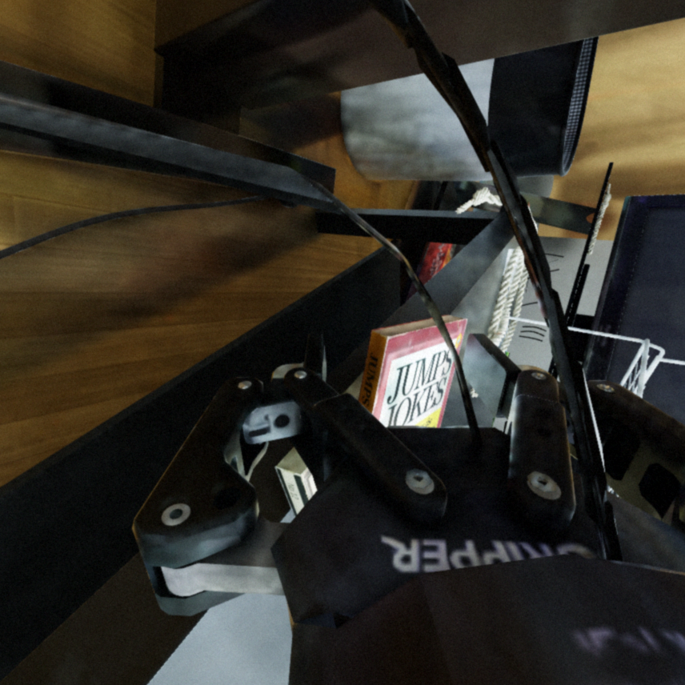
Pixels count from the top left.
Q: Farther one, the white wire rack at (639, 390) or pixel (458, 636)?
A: white wire rack at (639, 390)
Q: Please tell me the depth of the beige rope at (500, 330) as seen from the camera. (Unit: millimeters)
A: 502
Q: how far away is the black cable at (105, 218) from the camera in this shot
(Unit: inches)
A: 17.4
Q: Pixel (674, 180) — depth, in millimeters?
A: 1276
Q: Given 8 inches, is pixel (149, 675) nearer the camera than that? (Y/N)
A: Y
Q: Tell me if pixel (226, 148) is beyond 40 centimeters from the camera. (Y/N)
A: Y
